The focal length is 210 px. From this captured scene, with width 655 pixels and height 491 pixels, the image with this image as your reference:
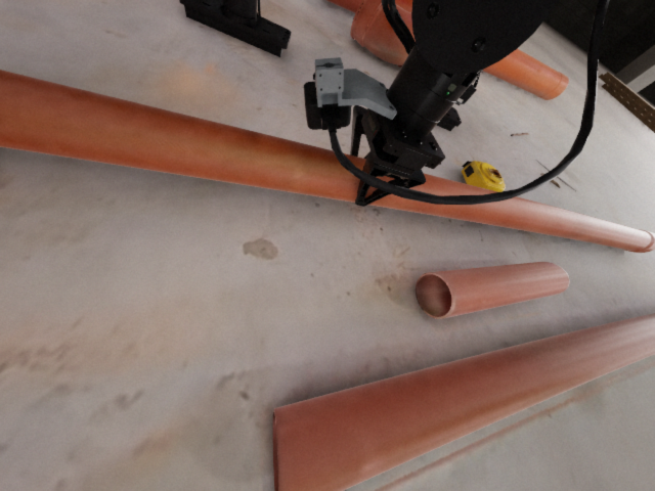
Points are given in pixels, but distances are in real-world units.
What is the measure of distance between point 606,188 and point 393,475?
1.26 meters

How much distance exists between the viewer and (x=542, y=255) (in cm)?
44.5

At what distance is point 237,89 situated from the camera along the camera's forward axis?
0.36 m

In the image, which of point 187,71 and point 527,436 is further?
point 187,71

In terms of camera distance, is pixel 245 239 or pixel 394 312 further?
pixel 394 312

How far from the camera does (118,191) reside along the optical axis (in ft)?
0.73

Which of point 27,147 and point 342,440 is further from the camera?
point 27,147

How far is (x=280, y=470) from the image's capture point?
128 mm

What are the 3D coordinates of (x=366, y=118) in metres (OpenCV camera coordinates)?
(0.040, -0.130, 0.213)

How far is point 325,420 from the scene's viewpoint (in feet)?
0.50

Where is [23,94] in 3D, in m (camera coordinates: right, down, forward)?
(-0.220, -0.109, 0.152)

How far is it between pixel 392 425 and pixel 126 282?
0.26 metres

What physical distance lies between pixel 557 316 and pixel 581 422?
15.5 centimetres

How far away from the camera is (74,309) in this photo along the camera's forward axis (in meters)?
0.17

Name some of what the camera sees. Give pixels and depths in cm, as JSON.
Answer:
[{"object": "long orange pipe", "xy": [36, 127], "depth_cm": 15.8}, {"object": "short orange pipe offcut", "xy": [477, 296], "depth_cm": 25.1}]

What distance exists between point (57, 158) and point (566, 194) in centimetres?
110.1

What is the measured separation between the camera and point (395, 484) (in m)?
0.19

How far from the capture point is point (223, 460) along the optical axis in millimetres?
161
